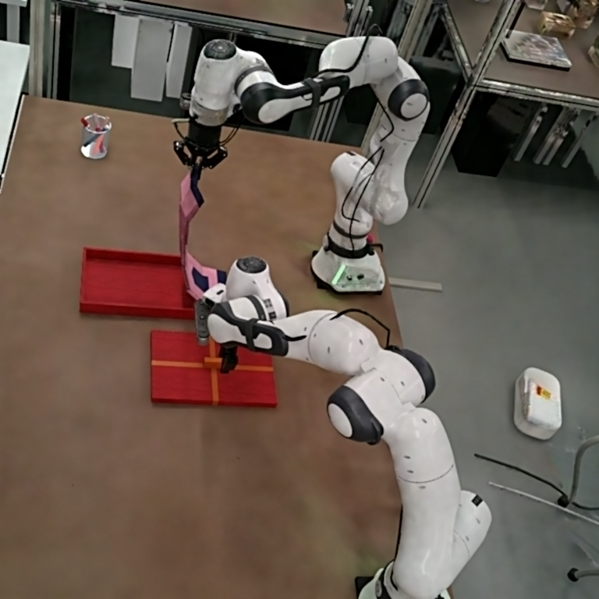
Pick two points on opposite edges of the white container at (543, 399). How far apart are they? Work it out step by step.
Physical span ≈ 17.6 cm
Edge pixels: (514, 403), (560, 403)
Span in pixels = 560 − 514 = 46 px
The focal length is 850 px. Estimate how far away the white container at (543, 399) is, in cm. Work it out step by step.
Depth = focal length × physical span ÷ span in pixels = 850 × 17.6 ÷ 46 = 325.2 cm
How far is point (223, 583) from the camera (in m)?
1.87
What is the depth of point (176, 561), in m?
1.87
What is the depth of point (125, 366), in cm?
219.0
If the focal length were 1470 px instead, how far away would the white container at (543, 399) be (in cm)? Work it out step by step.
Depth = focal length × physical span ÷ span in pixels = 1470 × 17.6 ÷ 46 = 562.4 cm
